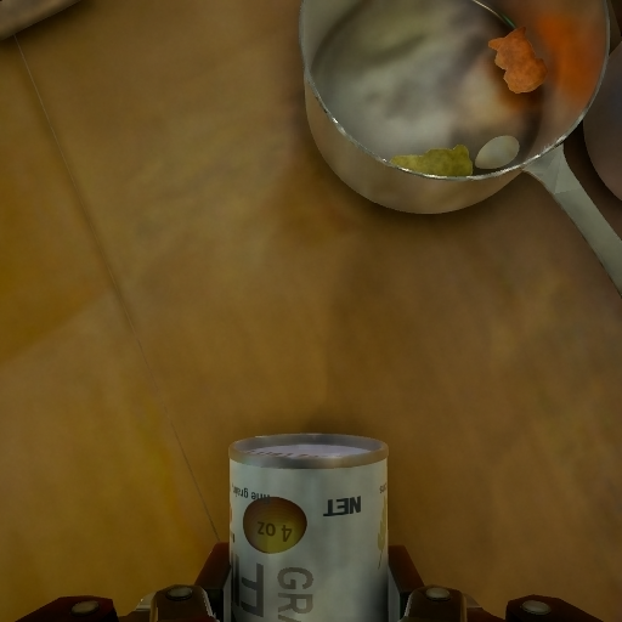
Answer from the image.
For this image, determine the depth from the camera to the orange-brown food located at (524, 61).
19.4 centimetres

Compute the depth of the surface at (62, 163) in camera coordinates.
20.4 centimetres

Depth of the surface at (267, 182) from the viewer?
20.3 centimetres

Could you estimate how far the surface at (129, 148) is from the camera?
20.4 centimetres

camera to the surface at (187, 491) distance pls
19.5 centimetres

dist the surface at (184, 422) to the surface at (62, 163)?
9.7 centimetres

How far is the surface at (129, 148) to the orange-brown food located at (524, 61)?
13.4 centimetres

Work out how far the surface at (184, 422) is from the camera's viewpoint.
19.7 centimetres

